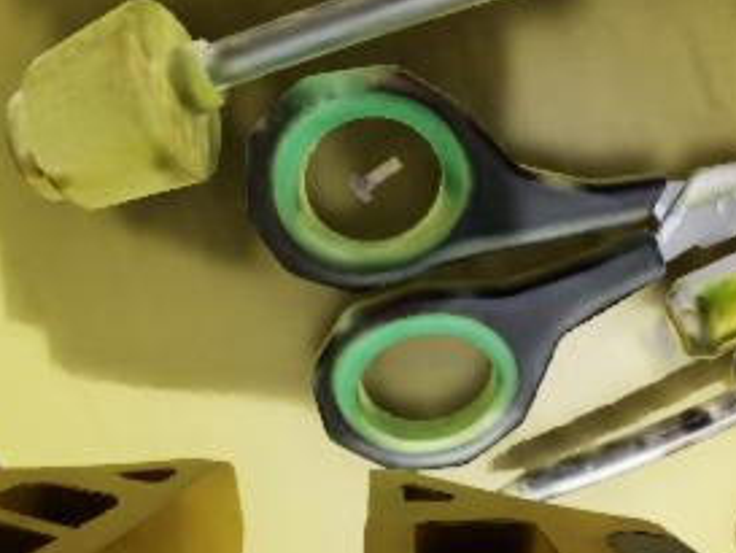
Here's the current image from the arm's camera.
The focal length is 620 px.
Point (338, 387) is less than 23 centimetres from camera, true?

Yes.

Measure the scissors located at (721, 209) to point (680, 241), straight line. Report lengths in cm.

0.9 centimetres or so.

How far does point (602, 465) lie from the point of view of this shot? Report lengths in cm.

I'd say 10.2 centimetres.

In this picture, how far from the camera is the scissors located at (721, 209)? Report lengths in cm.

Estimated at 9.1 centimetres.

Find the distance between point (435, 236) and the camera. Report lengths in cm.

The camera is 9.5 centimetres from point (435, 236).

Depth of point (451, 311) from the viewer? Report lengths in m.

It's roughly 0.099 metres from the lens.

